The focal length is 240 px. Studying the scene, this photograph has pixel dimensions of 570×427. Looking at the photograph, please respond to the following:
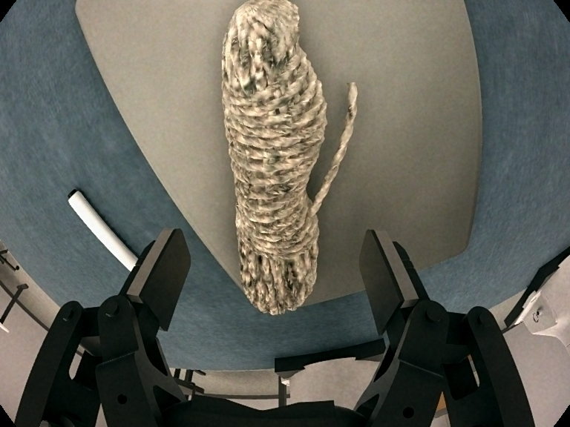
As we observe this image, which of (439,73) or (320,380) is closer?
(439,73)

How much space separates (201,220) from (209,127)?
0.210 ft

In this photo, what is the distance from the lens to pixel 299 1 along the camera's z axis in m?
0.08

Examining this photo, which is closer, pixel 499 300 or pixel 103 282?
pixel 103 282

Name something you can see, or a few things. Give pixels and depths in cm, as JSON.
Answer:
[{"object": "white marker", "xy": [92, 219], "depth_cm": 15.6}]

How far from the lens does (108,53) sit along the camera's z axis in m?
0.09

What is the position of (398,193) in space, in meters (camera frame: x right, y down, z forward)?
(0.073, -0.013, 0.140)

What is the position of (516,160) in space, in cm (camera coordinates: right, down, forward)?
(21.0, -4.8, 13.7)

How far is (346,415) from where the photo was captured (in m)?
0.04

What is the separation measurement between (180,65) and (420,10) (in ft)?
0.42

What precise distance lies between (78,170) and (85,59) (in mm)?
91

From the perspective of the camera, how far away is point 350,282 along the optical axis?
0.624 feet

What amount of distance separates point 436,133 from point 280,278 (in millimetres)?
128

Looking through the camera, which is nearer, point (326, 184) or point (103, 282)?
point (326, 184)

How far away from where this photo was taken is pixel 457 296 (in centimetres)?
25.0

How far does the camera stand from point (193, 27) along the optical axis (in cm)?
8.5

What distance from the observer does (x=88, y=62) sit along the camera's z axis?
9.6 centimetres

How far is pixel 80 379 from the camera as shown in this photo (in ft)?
0.15
